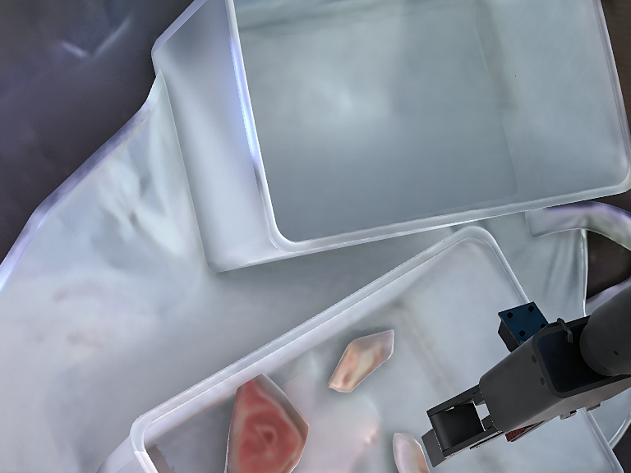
Give the depth of the spot at pixel (317,88) relative to the camera.
[A] 74 feet
[B] 7 feet
[C] 16 feet
[D] 34 feet
Answer:
B
Distance of the spot at pixel (592,101) from the lens?
[A] 7 feet
[B] 4 feet
Answer:
A
Tell me how far it is between the spot at pixel (317,88) and the spot at pixel (214,383).
[A] 4 feet
[B] 1 foot
[C] 9 feet
[D] 2 feet
Answer:
B
Find the distance between the spot at pixel (340,366) and the camera.
[A] 11 feet
[B] 7 feet
[C] 30 feet
[D] 19 feet
Answer:
B
Checking: how far is the spot at pixel (214,383) from my camera right now?
[A] 16 feet
[B] 4 feet
[C] 10 feet
[D] 6 feet
Answer:
D
How far apart, point to point, are the spot at pixel (592,101) and the spot at pixel (340,366)? Round it.
Answer:
1 foot
Let me know the depth of the spot at pixel (276,284).
[A] 7 feet
[B] 14 feet
Answer:
A
